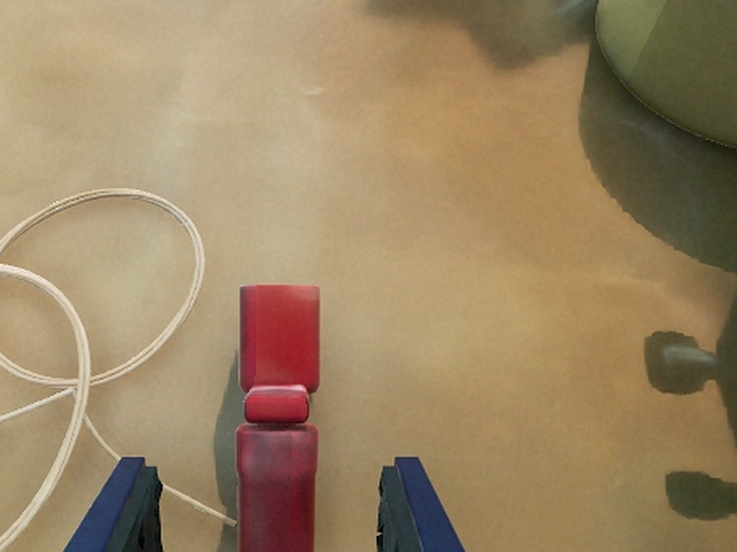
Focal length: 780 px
**Can you tell me the distance from the gripper's fingers to the red string winder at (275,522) (m)? Reply in plain English.**
From the end effector fingertips to the red string winder it is 0.014 m.

**Estimate the left/right move needed to align the gripper with the surface at (97,377). In m, please. Reply in plain English.**
Compared with the fingertips, the surface at (97,377) sits off to the side by 0.043 m to the left.

**Estimate the left/right move needed to align the gripper with the string coil located at (140,361). In m, please. Reply in plain English.**
The sideways correction needed to align the end effector with the string coil located at (140,361) is 0.033 m to the left.

**fingertips—the surface at (86,407) distance (m)? Reply in plain English.**
The gap from the gripper tips to the surface at (86,407) is around 0.075 m.

